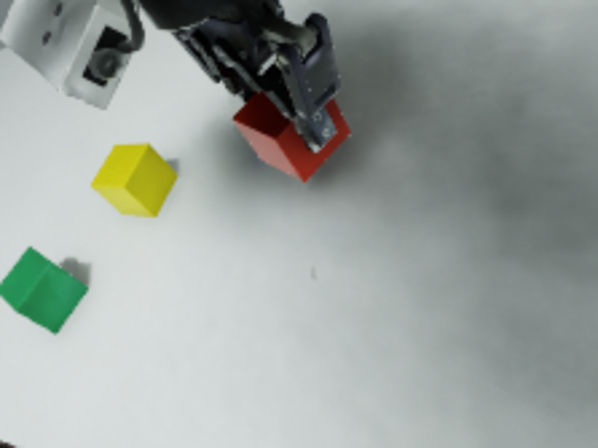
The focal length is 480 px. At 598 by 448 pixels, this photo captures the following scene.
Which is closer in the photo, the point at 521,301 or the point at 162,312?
the point at 521,301

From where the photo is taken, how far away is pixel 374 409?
27.2 centimetres

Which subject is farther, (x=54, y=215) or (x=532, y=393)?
(x=54, y=215)

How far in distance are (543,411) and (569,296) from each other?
57mm

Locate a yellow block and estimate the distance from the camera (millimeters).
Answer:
[138,178], 395 millimeters

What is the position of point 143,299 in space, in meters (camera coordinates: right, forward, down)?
(-0.129, 0.371, 0.061)

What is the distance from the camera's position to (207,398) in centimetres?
30.5

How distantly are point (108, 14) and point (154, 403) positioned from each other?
0.834 feet

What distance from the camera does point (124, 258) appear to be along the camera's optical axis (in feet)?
1.331

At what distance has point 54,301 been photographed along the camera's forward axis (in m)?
0.375

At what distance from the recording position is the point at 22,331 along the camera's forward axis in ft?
1.326

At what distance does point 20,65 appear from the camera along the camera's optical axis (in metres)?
0.846

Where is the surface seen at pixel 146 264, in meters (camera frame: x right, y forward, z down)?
(-0.134, 0.392, 0.035)

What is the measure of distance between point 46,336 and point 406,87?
1.186ft

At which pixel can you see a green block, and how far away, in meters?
[38,296], 0.361 meters

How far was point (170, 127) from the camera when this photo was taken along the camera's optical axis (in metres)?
0.493

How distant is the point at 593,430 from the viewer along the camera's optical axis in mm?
242

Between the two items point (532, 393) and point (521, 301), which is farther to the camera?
point (521, 301)

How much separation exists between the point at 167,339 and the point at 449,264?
0.190 m
